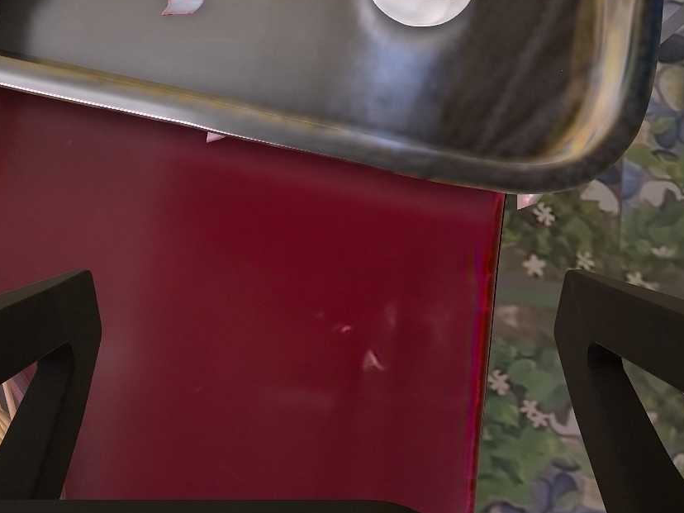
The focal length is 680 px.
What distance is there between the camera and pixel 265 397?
23.2 cm

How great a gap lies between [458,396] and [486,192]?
0.074 metres

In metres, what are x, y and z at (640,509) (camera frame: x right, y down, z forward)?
(0.042, 0.036, 0.099)

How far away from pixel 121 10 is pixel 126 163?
59 mm

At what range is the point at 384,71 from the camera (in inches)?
10.00

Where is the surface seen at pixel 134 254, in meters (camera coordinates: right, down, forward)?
(-0.073, -0.001, 0.237)

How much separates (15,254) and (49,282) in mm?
146

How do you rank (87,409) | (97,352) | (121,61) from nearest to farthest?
(97,352) → (87,409) → (121,61)

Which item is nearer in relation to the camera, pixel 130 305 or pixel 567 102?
pixel 130 305

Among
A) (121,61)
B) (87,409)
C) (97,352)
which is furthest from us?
(121,61)

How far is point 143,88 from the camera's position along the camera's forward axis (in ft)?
0.753

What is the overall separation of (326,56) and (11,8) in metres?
0.119

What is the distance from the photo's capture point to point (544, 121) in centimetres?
25.5

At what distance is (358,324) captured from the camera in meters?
0.239

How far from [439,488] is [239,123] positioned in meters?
0.140

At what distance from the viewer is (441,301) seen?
24.2cm

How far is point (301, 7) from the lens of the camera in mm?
256

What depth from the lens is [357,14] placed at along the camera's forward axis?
0.257 metres

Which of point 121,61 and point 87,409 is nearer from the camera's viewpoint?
point 87,409

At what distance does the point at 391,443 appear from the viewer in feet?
0.761

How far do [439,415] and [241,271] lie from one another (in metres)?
0.085

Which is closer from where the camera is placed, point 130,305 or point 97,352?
point 97,352

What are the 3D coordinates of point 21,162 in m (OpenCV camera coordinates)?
(-0.116, -0.034, 0.240)
